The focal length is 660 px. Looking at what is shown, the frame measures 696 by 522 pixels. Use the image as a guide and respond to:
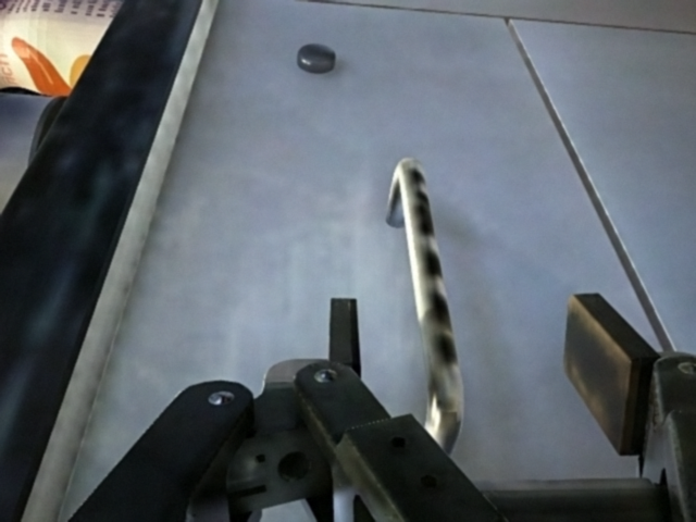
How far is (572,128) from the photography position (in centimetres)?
30.0

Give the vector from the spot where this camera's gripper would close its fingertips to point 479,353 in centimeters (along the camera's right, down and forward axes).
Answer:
(1.1, 1.1, 2.7)

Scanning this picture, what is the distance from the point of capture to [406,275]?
8.57 inches

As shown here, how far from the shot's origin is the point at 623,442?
0.437 feet

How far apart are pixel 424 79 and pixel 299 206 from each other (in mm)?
120

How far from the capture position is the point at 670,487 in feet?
0.297

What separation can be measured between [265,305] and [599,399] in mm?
100

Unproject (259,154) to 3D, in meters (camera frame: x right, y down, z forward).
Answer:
(-0.035, -0.042, 0.261)

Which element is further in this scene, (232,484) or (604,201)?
(604,201)

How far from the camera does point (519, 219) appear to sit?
0.808ft

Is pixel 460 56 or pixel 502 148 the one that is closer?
pixel 502 148

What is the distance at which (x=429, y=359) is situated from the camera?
0.156 meters

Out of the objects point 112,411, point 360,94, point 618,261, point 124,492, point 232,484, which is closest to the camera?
point 124,492

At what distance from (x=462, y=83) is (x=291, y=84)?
0.084 meters

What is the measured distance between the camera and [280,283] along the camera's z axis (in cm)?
21.0

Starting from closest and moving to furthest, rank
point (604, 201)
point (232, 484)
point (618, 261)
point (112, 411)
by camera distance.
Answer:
1. point (232, 484)
2. point (112, 411)
3. point (618, 261)
4. point (604, 201)

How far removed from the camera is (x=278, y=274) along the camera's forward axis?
0.212 m

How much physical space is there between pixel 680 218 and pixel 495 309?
3.94 inches

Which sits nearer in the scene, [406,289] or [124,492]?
[124,492]

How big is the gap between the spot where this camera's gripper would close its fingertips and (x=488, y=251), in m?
0.068

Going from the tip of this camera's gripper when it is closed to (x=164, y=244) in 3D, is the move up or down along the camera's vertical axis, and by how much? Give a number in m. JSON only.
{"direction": "up", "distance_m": 0.023}

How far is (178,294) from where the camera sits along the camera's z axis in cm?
20.2

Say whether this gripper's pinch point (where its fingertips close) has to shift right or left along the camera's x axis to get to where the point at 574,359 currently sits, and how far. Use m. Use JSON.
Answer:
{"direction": "right", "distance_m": 0.027}

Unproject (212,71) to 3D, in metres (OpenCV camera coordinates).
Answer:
(-0.063, -0.089, 0.307)

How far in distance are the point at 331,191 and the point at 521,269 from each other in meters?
0.075

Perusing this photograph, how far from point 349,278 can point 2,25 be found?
0.384 meters

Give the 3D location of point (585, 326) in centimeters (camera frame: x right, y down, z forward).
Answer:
(5.5, 1.5, 15.3)
